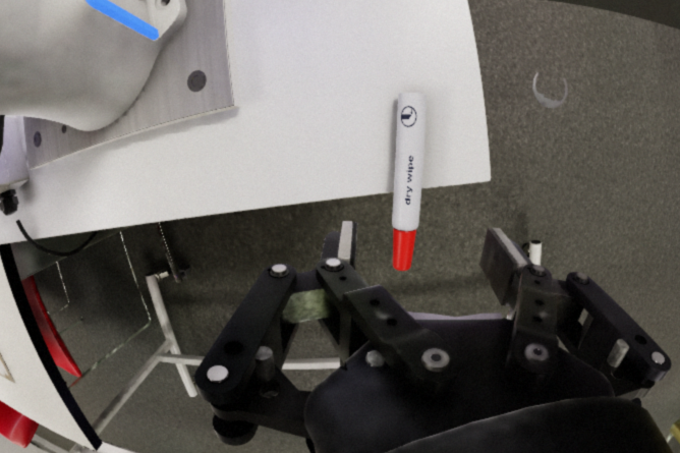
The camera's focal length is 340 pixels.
claw alignment to the point at (431, 153): Right: 0.7 in, then up: 1.1 in
left/right shift for the point at (299, 29): Left: 3.0 in
distance, fingertips to the marker at (411, 120): 3.1 in
